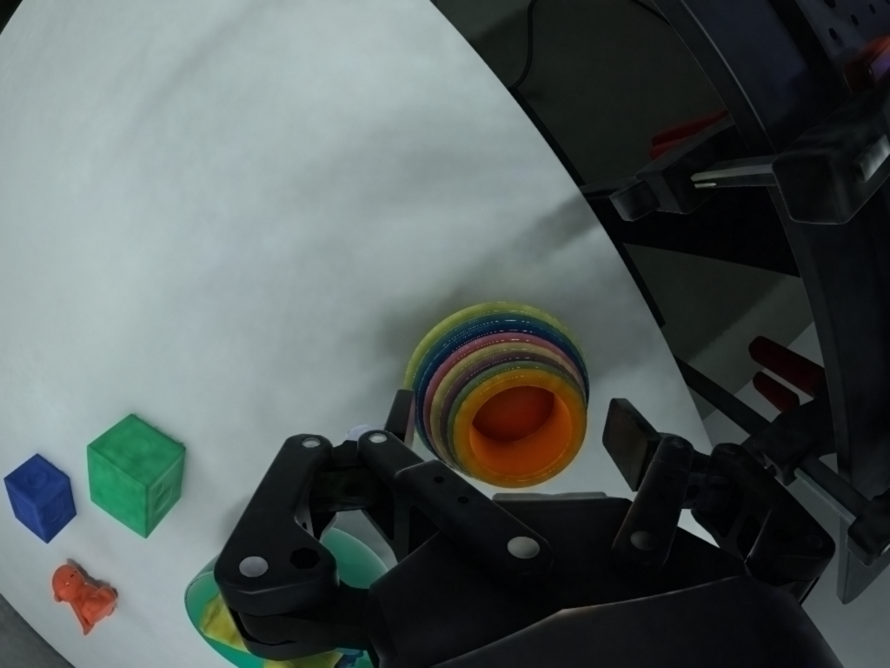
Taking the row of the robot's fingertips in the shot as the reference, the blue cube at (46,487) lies below it.
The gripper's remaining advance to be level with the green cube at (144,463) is 2 cm.
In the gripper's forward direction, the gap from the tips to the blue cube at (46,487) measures 3 cm.
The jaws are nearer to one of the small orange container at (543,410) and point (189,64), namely the small orange container at (543,410).
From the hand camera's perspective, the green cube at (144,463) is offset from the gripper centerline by 6 cm down.
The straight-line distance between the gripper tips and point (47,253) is 35 cm.
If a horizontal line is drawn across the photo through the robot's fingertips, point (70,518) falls below it.
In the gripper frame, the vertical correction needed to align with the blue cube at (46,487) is 12 cm down.
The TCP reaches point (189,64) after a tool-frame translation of 18 cm left, 18 cm up and 6 cm forward.
